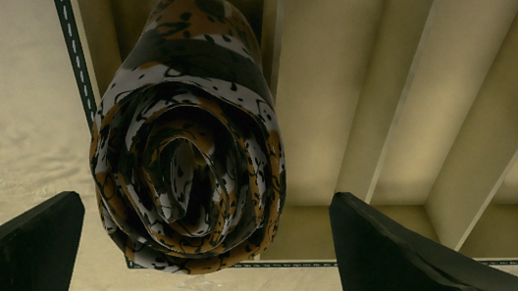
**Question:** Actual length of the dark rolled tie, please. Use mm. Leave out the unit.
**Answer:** 111

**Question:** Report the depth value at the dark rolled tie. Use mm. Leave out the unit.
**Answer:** 122

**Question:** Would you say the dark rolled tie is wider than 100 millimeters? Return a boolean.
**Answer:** false

